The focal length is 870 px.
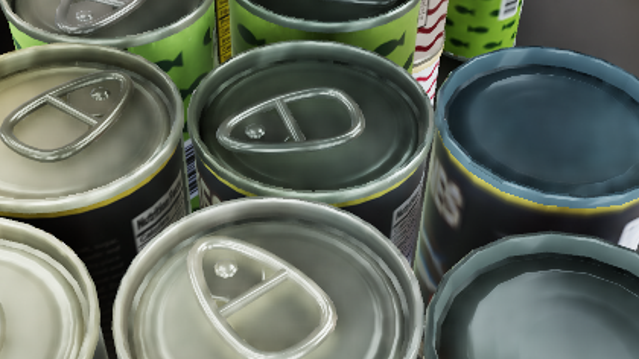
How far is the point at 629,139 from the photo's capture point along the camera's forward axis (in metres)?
0.191

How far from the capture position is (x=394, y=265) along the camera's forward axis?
6.33 inches

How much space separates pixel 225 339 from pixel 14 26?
112 mm

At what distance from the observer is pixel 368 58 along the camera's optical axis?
207mm

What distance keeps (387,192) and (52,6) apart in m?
0.103

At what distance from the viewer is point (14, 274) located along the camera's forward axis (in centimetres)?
15.9

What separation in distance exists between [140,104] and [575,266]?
100 millimetres

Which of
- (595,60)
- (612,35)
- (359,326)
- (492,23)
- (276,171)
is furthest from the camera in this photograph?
(612,35)

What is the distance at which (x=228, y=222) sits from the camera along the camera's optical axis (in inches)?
6.71

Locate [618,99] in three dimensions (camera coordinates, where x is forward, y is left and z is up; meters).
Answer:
(0.200, -0.069, 0.019)

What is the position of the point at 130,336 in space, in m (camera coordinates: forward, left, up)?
(0.150, 0.033, -0.027)

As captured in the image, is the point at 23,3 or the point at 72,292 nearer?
the point at 72,292

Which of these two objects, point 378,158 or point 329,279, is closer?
point 329,279

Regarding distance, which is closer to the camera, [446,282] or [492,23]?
[446,282]

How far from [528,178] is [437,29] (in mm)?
182

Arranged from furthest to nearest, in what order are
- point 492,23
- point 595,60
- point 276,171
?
point 492,23 > point 595,60 > point 276,171

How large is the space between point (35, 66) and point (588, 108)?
0.128 m

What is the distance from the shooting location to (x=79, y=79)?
0.648 ft

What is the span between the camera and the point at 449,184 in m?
0.191

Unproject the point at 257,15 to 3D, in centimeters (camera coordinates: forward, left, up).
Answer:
(22.0, 1.5, 4.1)

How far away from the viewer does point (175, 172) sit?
18.9cm

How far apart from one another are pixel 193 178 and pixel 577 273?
4.83 inches

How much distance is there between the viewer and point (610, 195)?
17.3cm
